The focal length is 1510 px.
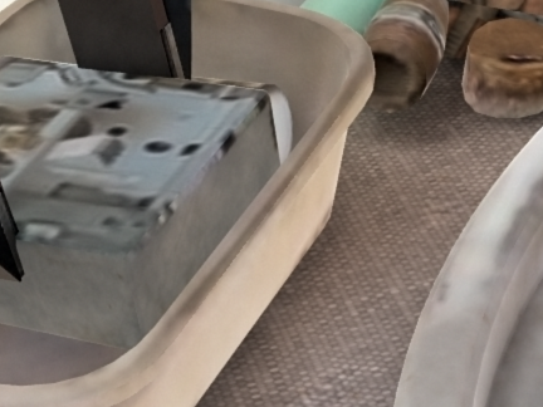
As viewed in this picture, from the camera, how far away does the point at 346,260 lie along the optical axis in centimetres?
38.3

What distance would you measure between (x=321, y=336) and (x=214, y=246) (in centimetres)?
3.8

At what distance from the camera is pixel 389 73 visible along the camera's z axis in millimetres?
414

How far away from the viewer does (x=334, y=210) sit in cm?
40.2

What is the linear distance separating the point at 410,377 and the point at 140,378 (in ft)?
0.18

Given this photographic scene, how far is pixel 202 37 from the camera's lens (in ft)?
1.33

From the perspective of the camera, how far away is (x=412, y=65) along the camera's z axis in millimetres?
411

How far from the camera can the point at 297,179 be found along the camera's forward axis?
33.5 cm

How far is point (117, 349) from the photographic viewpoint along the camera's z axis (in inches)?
14.09

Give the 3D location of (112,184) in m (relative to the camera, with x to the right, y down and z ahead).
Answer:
(-0.035, -0.004, 0.329)

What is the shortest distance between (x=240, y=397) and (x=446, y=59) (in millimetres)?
159

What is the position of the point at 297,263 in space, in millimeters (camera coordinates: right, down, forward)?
(6, 15, 375)

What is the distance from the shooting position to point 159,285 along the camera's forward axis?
31.9cm

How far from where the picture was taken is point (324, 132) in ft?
1.14

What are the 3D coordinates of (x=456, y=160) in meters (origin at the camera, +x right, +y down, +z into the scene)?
(0.051, -0.012, 0.416)
